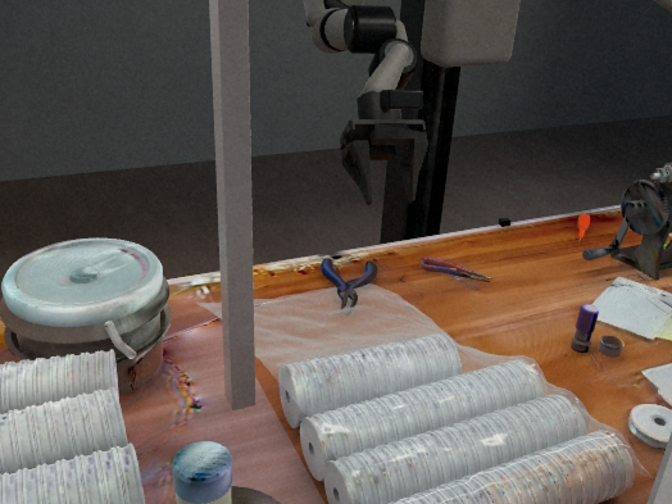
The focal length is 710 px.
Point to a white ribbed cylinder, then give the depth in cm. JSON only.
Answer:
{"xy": [562, 490], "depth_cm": 56.7}

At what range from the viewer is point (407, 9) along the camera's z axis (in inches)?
56.57

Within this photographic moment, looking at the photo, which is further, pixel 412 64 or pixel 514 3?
pixel 514 3

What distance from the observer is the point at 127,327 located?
2.189ft

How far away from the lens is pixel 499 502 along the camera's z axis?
546 mm

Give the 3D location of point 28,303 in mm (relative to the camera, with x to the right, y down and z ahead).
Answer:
(-275, 46, 647)

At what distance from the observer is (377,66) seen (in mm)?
943

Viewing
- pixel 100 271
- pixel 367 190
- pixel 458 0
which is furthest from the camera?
pixel 458 0

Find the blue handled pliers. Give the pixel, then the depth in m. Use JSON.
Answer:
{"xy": [332, 275], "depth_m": 0.924}

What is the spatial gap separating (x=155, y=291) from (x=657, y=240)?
675mm

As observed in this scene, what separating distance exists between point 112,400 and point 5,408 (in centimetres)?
9.2

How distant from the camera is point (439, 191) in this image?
157.9 centimetres

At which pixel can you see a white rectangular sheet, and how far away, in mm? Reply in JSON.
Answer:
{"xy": [632, 316], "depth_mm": 883}

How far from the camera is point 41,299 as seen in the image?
657 mm

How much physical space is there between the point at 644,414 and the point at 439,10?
0.839 meters

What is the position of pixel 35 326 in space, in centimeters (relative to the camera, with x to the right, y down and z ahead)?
(-27.1, 6.7, 65.0)

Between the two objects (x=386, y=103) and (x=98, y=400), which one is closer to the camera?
(x=98, y=400)

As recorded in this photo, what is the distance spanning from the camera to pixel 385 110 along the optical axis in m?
0.903

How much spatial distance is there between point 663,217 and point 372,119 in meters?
0.408

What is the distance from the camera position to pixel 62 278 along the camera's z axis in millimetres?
699
